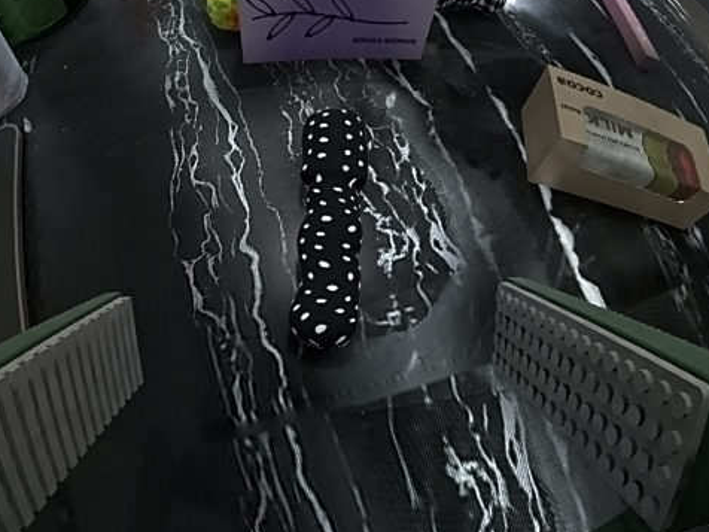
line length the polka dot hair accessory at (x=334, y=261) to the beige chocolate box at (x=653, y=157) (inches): 6
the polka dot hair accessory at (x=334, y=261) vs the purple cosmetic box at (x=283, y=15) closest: polka dot hair accessory
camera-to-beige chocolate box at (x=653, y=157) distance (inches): 6
